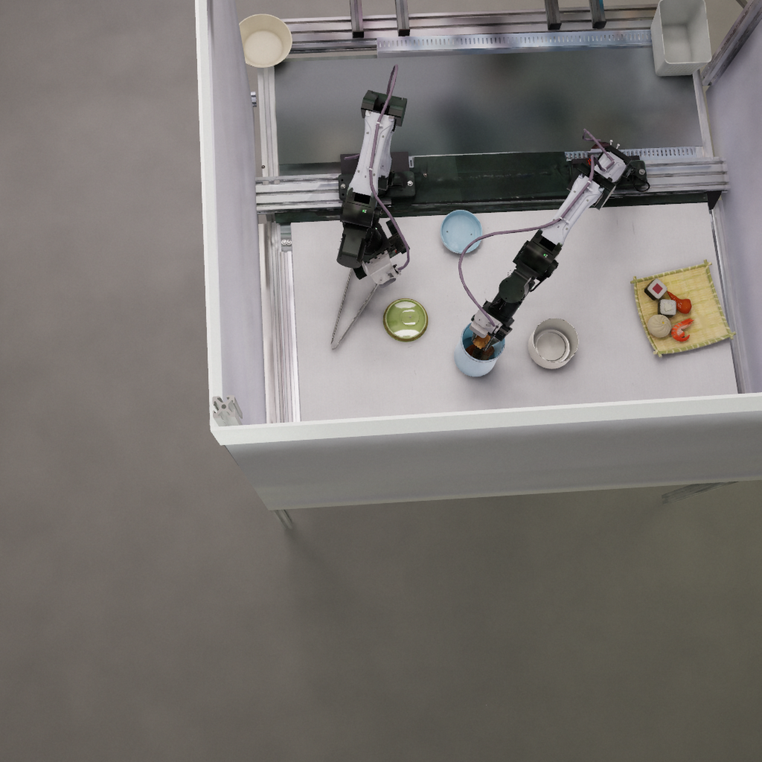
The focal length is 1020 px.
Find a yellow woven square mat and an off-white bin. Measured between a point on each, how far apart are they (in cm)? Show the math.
Yellow woven square mat: at (712, 315), depth ≈ 259.2 cm
Off-white bin: at (673, 56), depth ≈ 276.1 cm
Difference across the image ≈ 71.5 cm
Depth difference = 276.1 - 259.2 = 16.9 cm
Distance = √(difference across the image² + depth difference²) = √(71.5² + 16.9²) = 73.5 cm
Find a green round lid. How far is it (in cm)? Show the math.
Position in the image: (409, 315)
Opposite edges: (383, 320), (428, 320)
Size in the image = 428 - 383 = 45 px
Actual size ≈ 11.3 cm
Distance from the camera = focal length · actual size / size in the image = 1020 · 11.3 / 45 = 256.1 cm
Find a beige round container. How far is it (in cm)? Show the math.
Position in the image: (273, 47)
Opposite edges: (262, 14), (271, 66)
Size in the image = √((271 - 262)² + (66 - 14)²) = 53 px
Actual size ≈ 14.4 cm
Distance from the camera = focal length · actual size / size in the image = 1020 · 14.4 / 53 = 277.1 cm
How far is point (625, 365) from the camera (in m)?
2.565
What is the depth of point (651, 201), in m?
2.689
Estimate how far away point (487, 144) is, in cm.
268.8
